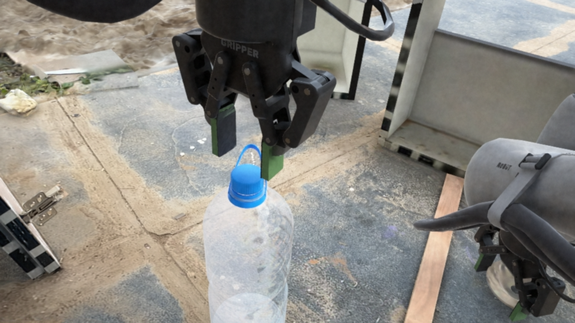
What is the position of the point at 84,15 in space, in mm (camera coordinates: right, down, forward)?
(-130, -94, 281)

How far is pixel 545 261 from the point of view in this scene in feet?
0.924

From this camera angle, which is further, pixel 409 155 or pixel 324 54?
pixel 324 54

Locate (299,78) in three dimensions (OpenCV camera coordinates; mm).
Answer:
(8, -57, 304)

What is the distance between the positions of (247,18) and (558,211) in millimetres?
262

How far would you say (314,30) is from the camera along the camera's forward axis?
1.343 m

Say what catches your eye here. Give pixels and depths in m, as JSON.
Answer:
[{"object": "light wooden strip", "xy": [418, 304], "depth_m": 0.675}, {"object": "clear water bottle", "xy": [242, 222], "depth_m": 0.400}]

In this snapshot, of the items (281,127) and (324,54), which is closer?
(281,127)

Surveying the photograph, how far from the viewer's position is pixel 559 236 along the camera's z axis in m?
0.285

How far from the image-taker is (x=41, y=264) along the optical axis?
66.4cm

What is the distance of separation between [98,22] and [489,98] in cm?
89.0

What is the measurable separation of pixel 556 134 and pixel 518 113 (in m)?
0.492

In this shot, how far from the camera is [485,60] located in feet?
3.065

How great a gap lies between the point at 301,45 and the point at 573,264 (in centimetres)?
120.9

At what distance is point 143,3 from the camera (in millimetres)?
275

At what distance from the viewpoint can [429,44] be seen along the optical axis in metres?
0.981

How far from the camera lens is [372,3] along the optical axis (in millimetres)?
251

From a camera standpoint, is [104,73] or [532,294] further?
[104,73]
